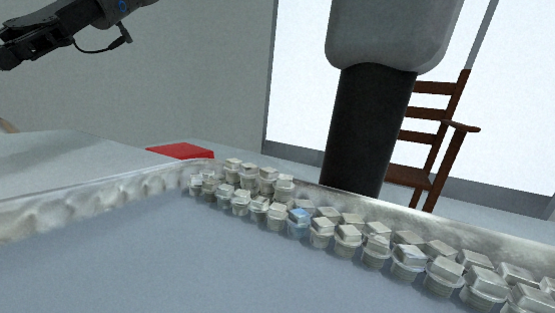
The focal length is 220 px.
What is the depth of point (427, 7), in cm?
29.6
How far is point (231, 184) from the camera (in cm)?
29.8
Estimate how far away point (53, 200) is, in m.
0.20
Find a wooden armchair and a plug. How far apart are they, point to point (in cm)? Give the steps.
Wooden armchair: pixel (398, 177), depth ≈ 129.9 cm
Plug: pixel (491, 287), depth ≈ 16.7 cm
Difference across the image ≈ 62.5 cm
Depth difference = 129.9 - 16.7 = 113.2 cm
Distance = √(difference across the image² + depth difference²) = √(62.5² + 113.2²) = 129.3 cm
